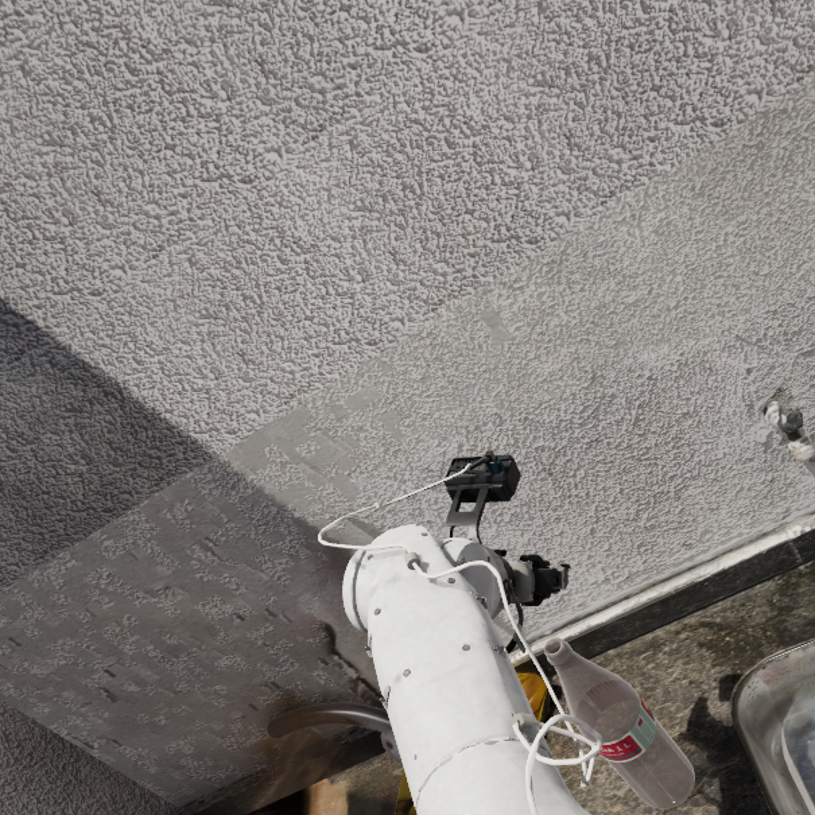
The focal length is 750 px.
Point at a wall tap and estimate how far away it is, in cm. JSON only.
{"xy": [787, 425], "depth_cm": 89.7}
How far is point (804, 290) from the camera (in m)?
0.88
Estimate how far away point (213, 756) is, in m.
1.33
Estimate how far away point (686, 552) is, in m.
1.11
